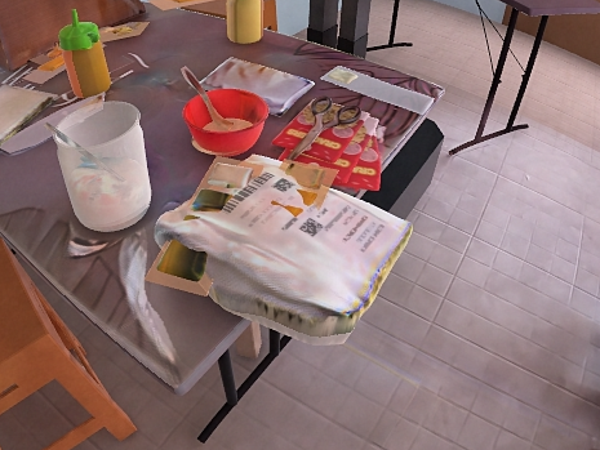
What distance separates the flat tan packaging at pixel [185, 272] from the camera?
15.0 inches.

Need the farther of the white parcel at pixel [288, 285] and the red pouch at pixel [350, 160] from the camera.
The red pouch.

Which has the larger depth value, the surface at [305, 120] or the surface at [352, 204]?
The surface at [305, 120].

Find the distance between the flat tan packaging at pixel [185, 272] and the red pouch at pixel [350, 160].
10.1 inches.

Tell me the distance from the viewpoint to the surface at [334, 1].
44.4 inches.

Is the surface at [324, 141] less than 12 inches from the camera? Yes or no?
No.

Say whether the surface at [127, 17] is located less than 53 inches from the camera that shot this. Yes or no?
Yes.

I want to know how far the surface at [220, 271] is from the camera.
15.2 inches.

